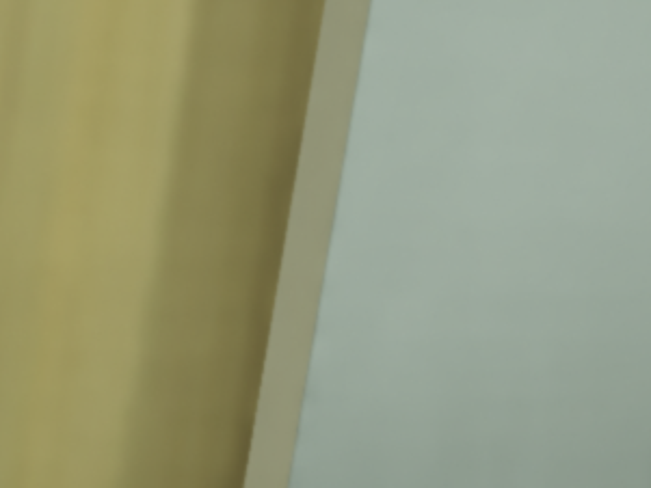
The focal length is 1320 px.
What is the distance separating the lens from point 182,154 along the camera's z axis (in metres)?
0.106

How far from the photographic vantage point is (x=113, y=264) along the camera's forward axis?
0.106 metres

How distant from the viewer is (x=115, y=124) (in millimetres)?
105

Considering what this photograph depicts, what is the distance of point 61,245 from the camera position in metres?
0.105

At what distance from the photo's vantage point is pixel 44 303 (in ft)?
0.344

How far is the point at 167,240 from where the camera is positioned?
4.19 inches

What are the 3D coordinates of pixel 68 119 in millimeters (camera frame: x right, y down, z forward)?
(-20, -10, 104)

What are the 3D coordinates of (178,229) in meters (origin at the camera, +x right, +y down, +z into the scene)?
(-0.012, -0.001, 0.106)

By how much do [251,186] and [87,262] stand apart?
0.047ft

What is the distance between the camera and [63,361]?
0.105 m

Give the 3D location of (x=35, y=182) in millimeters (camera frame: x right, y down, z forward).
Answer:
(-23, -5, 104)

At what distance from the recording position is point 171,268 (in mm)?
107

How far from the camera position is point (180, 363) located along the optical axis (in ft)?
0.351
